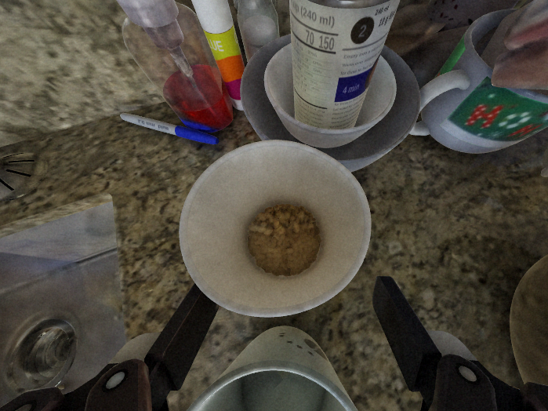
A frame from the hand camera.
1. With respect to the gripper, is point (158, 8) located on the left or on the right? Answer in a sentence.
The answer is left.
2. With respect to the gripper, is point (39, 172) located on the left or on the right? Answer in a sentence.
The answer is left.
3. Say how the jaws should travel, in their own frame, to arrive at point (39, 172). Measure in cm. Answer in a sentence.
Using the gripper's own axes, the move from the fingertips to point (39, 172) is 30.1cm to the left, 4.2cm up and 12.0cm forward.
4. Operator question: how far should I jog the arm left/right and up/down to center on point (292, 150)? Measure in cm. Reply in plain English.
0.2cm to the left and 7.1cm up in the gripper's own frame.
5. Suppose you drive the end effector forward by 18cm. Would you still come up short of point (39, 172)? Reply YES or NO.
NO
